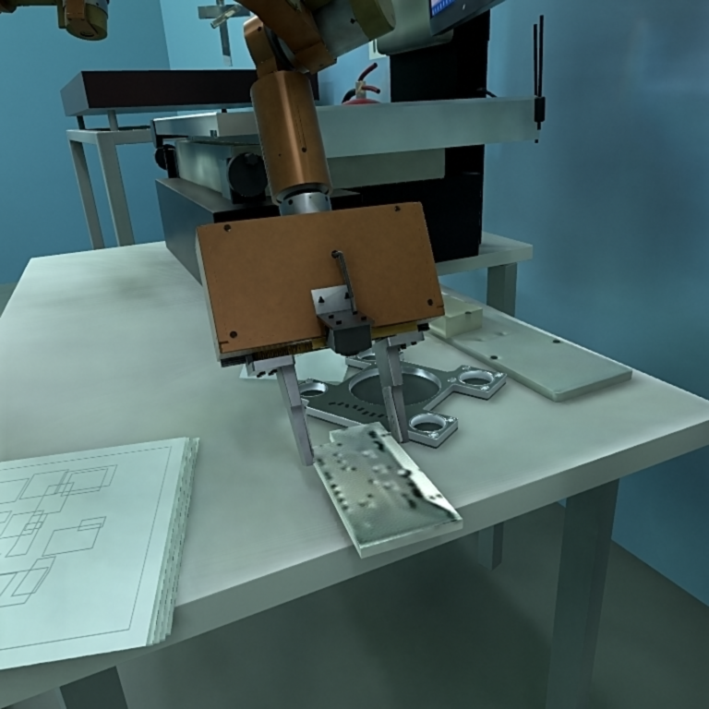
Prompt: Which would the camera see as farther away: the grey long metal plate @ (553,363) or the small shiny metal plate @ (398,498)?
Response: The grey long metal plate.

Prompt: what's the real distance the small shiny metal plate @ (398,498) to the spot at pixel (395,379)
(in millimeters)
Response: 86 millimetres.

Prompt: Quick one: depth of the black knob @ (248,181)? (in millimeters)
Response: 699 millimetres.

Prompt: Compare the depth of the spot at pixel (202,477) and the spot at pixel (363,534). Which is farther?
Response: The spot at pixel (202,477).

